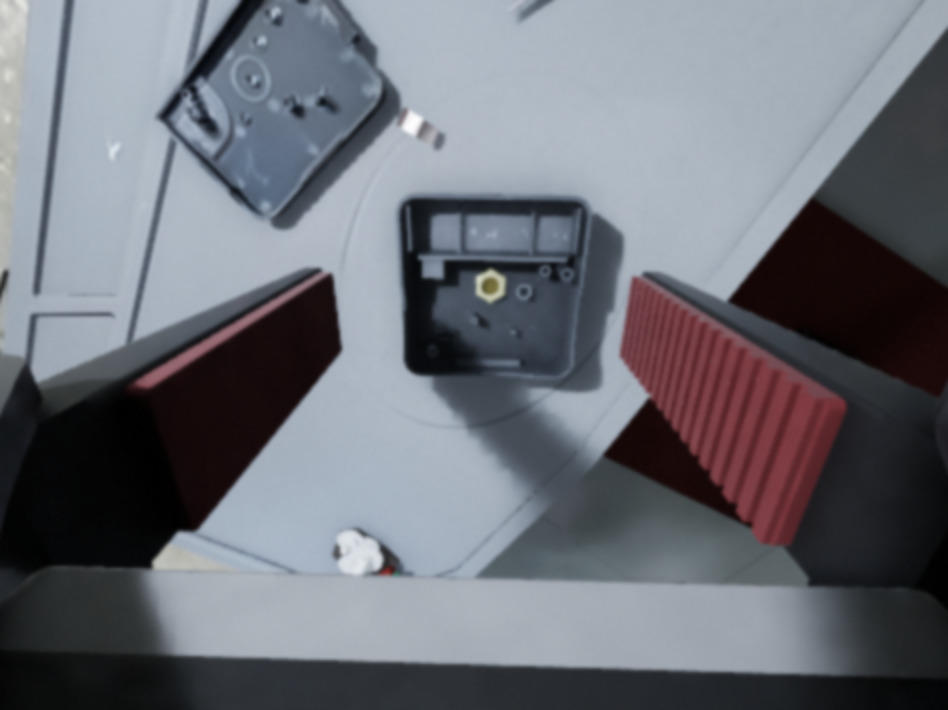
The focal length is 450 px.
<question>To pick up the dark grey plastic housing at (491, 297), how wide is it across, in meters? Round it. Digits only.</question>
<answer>0.06</answer>
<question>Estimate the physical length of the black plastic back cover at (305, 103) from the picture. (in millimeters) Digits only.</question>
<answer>60</answer>
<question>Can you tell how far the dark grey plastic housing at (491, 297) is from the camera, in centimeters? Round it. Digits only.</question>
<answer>15</answer>
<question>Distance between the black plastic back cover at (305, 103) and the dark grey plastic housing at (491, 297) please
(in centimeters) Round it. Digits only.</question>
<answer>8</answer>
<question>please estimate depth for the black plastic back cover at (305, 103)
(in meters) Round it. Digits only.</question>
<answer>0.13</answer>
